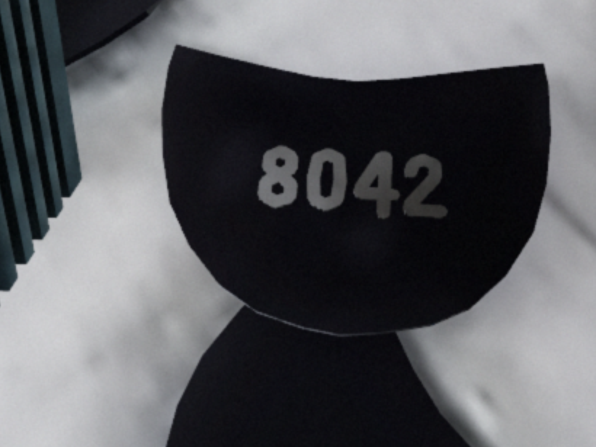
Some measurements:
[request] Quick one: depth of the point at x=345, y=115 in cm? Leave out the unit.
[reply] 11.1
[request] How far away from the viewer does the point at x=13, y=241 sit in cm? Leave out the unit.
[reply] 7.5
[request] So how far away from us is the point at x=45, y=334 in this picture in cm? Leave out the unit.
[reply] 10.9
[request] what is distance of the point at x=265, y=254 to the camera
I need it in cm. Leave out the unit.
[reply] 10.6
